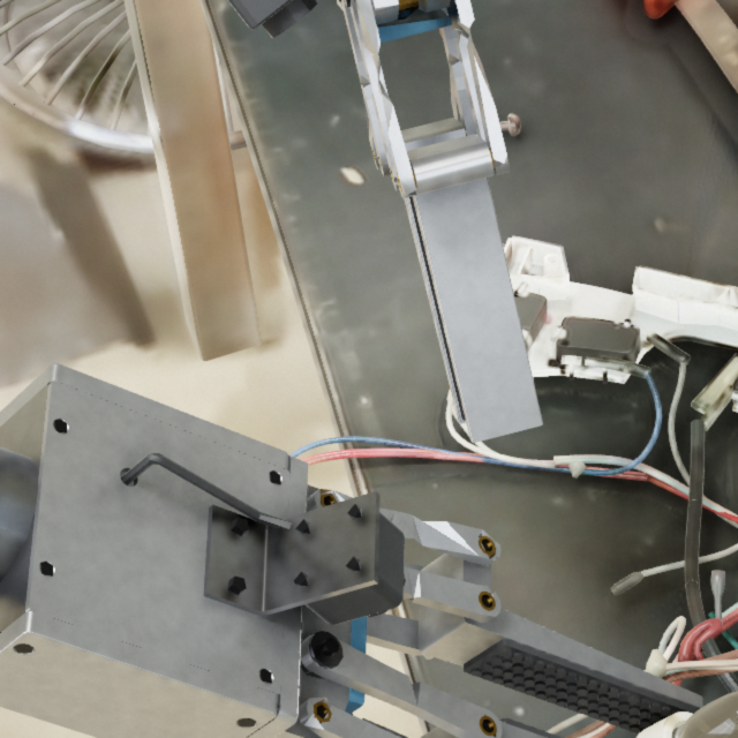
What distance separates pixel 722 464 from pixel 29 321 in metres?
1.22

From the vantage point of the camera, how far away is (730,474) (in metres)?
1.00

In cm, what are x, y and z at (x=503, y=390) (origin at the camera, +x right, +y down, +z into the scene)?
(4.0, 0.6, 83.5)

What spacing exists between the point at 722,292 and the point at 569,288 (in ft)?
0.18

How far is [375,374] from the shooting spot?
1.04m

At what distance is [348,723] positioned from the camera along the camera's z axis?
754mm

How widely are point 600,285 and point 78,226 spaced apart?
1203 millimetres

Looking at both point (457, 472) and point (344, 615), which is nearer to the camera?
point (344, 615)

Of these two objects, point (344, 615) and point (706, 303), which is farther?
point (706, 303)

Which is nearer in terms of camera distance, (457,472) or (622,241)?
(457,472)

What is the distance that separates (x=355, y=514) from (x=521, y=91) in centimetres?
42.5

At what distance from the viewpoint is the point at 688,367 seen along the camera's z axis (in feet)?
3.38

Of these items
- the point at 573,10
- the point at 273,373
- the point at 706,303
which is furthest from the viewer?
the point at 273,373

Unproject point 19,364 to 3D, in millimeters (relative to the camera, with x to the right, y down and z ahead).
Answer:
(-263, -3, 2129)

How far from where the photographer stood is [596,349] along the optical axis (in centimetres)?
100.6

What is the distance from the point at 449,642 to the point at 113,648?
132mm

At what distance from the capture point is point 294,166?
43.95 inches

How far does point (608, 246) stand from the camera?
1.07 m

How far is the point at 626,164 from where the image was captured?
110.2 centimetres

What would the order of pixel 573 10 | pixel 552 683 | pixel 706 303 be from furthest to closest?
1. pixel 573 10
2. pixel 706 303
3. pixel 552 683

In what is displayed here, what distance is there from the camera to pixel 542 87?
113.5 cm

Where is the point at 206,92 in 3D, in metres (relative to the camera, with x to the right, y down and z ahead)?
(-0.110, -0.187, 1.923)

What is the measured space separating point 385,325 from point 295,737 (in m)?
0.33
